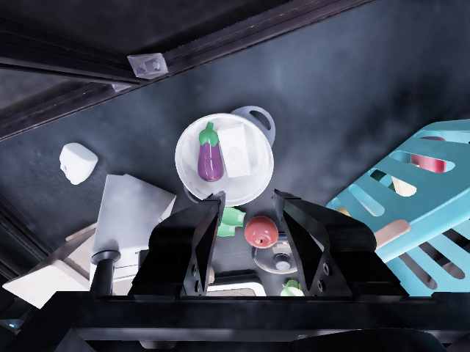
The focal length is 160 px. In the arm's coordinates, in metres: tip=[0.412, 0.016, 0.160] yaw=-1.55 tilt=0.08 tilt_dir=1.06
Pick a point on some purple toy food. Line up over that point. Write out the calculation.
Purple toy food: pixel (208, 151)
Going straight down, the gripper lands at: (249, 155)
Gap right in the picture ≈ -0.053 m
Gap up in the picture ≈ 0.017 m
Picture right, in the arm's axes = (cos(yaw), sin(yaw)) = (cos(-1.55), sin(-1.55)) = (0.021, -1.000)
Picture up, in the arm's axes = (-sin(yaw), cos(yaw)) = (1.000, 0.021)
Move = gap right × picture right + gap up × picture up = -0.053 × (0.021, -1.000) + 0.017 × (1.000, 0.021) = (0.016, 0.053) m
Target = tip + move = (0.412, 0.016) + (0.016, 0.053) = (0.428, 0.069) m
Length of the move = √(0.016² + 0.053²) = 0.055 m
Lined up before moving (within 0.02 m)? 0.055 ≥ 0.02, so no
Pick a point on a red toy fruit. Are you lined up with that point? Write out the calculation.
Red toy fruit: pixel (255, 232)
Going straight down, the gripper lands at: (249, 155)
Gap right in the picture ≈ 0.012 m
Gap up in the picture ≈ -0.113 m
Picture right, in the arm's axes = (cos(yaw), sin(yaw)) = (cos(-1.55), sin(-1.55)) = (0.021, -1.000)
Picture up, in the arm's axes = (-sin(yaw), cos(yaw)) = (1.000, 0.021)
Move = gap right × picture right + gap up × picture up = 0.012 × (0.021, -1.000) + (-0.113) × (1.000, 0.021) = (-0.113, -0.014) m
Target = tip + move = (0.412, 0.016) + (-0.113, -0.014) = (0.299, 0.002) m
Length of the move = √((-0.113)² + (-0.014)²) = 0.114 m
Lined up (within 0.02 m)? 0.114 ≥ 0.02, so no
